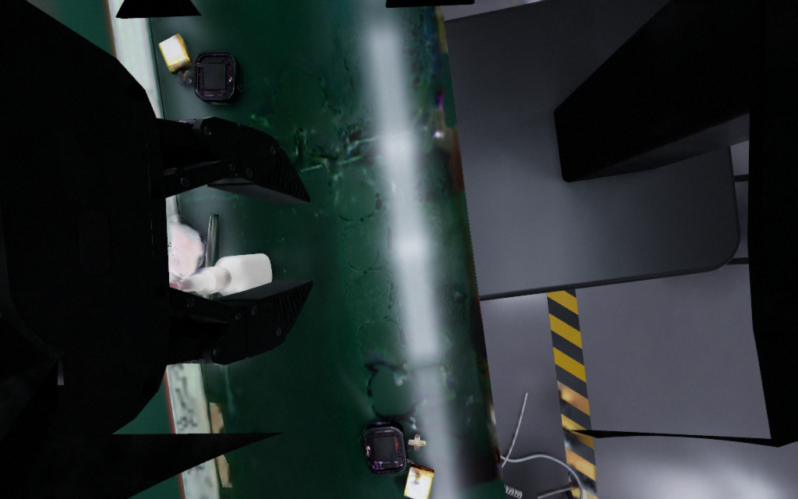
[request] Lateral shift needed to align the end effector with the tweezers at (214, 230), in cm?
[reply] 10.8 centimeters to the left
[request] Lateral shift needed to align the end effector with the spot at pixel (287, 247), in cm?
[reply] 3.8 centimeters to the left
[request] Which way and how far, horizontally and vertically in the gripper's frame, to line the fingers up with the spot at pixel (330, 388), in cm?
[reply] 0.2 centimeters to the right; 14.4 centimeters down
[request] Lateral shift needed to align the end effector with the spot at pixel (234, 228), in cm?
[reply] 9.3 centimeters to the left
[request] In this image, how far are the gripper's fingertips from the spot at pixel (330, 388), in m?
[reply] 0.159 meters
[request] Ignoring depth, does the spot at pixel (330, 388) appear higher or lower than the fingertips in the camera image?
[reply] lower
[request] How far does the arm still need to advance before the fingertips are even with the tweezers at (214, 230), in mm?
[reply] 58 millimeters
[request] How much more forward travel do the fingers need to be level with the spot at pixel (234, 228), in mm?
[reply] 66 millimeters
